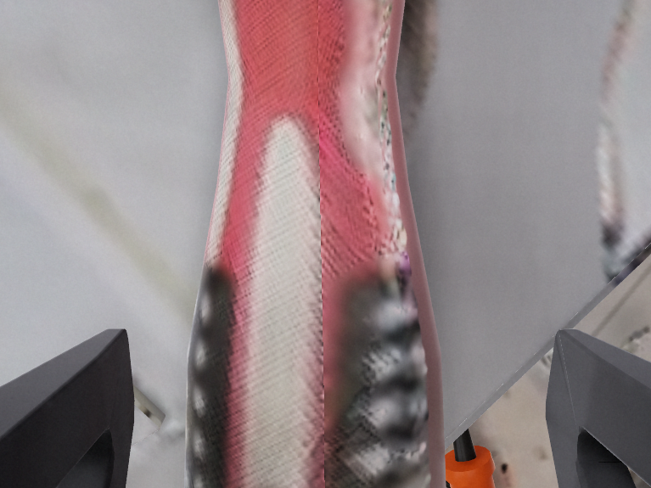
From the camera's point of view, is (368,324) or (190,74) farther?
(190,74)

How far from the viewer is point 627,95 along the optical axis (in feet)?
0.508

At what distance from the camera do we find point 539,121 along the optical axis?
0.512 feet

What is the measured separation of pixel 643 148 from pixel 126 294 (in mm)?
89

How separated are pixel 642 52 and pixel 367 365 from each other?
0.069m

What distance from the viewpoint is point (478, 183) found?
159 millimetres

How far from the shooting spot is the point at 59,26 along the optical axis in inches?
6.09

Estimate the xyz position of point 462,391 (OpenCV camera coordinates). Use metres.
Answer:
(0.024, 0.026, 0.167)

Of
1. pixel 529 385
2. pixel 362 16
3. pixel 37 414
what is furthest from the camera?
pixel 529 385

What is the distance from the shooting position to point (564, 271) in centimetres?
16.1

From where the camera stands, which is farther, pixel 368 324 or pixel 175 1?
pixel 175 1

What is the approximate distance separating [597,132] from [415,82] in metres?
0.031

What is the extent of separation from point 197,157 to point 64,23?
0.030 meters

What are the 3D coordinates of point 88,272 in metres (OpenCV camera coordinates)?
(-0.041, 0.005, 0.164)

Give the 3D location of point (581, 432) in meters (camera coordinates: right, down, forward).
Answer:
(0.031, 0.023, 0.117)

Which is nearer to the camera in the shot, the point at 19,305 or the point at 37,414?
the point at 37,414

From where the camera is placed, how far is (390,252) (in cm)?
13.1

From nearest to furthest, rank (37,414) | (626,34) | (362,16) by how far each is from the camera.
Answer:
(37,414)
(362,16)
(626,34)

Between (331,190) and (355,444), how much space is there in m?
0.034

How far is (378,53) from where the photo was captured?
0.426 ft

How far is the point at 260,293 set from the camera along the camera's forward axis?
0.419 feet

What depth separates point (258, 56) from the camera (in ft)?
0.420
